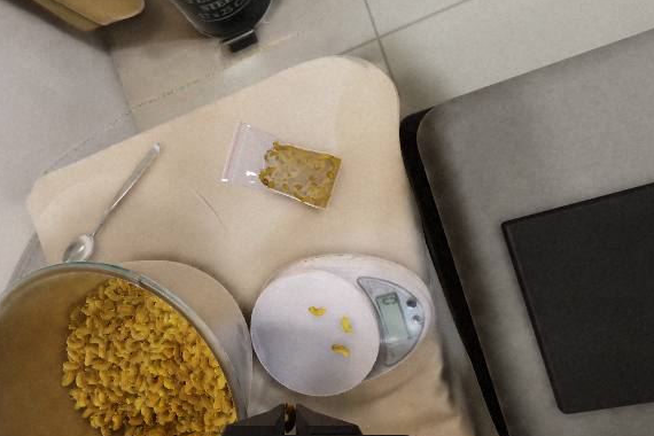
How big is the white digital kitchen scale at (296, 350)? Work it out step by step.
True size: about 15.6 cm
Opposite edges: (257, 354), (421, 280)
Apparent size = sqrt((421 - 257)^2 + (354 - 280)^2) = 180 px
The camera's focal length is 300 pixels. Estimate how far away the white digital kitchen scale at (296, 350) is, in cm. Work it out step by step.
Distance = focal length * true size / apparent size = 300 * 15.6 / 180 = 26.0 cm
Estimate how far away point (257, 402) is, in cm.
29.9
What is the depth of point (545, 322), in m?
0.290
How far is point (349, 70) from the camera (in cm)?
26.2
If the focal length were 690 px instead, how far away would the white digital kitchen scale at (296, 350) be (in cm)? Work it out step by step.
Distance = focal length * true size / apparent size = 690 * 15.6 / 180 = 59.8 cm
